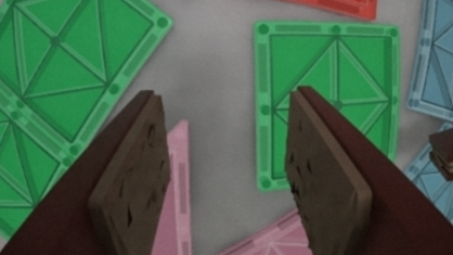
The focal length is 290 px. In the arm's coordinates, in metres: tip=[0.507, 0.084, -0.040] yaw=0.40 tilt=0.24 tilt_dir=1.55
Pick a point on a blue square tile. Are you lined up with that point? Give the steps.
Blue square tile: pixel (443, 72)
Going straight down, the gripper lands at: (212, 102)
Error right in the image ≈ 0.127 m
Error up in the image ≈ 0.011 m
Image right, in the arm's axes = (cos(yaw), sin(yaw)) = (cos(0.40), sin(0.40)) = (0.921, 0.389)
Image up, in the arm's axes = (-sin(yaw), cos(yaw)) = (-0.389, 0.921)
Move = error right · image right + error up · image up = 0.127 · (0.921, 0.389) + 0.011 · (-0.389, 0.921) = (0.113, 0.060) m
Goal = tip + move = (0.507, 0.084) + (0.113, 0.060) = (0.620, 0.144) m
Length of the move = √(0.113² + 0.060²) = 0.128 m
Lined up (within 0.02 m)? 0.128 ≥ 0.02, so no
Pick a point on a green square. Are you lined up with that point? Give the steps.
Green square: pixel (67, 5)
Going straight down, the gripper lands at: (212, 102)
Error right in the image ≈ -0.061 m
Error up in the image ≈ 0.044 m
Image right, in the arm's axes = (cos(yaw), sin(yaw)) = (cos(0.40), sin(0.40)) = (0.921, 0.389)
Image up, in the arm's axes = (-sin(yaw), cos(yaw)) = (-0.389, 0.921)
Move = error right · image right + error up · image up = -0.061 · (0.921, 0.389) + 0.044 · (-0.389, 0.921) = (-0.073, 0.017) m
Goal = tip + move = (0.507, 0.084) + (-0.073, 0.017) = (0.434, 0.101) m
Length of the move = √((-0.073)² + 0.017²) = 0.075 m
Lined up (within 0.02 m)? 0.075 ≥ 0.02, so no
